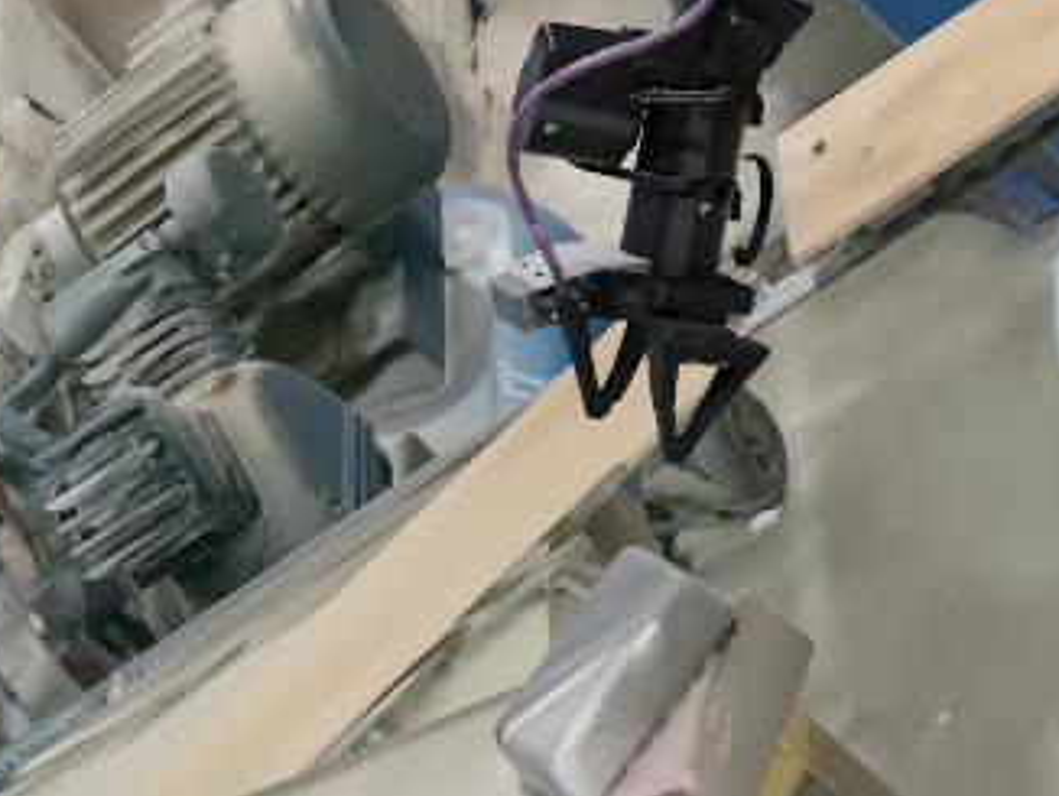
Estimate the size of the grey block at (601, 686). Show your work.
Actual span ≈ 15.0 cm
Opposite edges: (529, 782), (687, 572)
Apparent span = √((687 − 529)² + (782 − 572)²) = 263 px
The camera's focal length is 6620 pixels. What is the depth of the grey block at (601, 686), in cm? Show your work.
Distance from the camera = focal length × actual span / apparent span = 6620 × 15.0 / 263 = 377.6 cm
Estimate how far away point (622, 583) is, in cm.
376.7
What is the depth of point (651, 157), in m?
3.690
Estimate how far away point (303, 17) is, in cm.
524.1
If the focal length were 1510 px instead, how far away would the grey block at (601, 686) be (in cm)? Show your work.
Distance from the camera = focal length × actual span / apparent span = 1510 × 15.0 / 263 = 86.1 cm
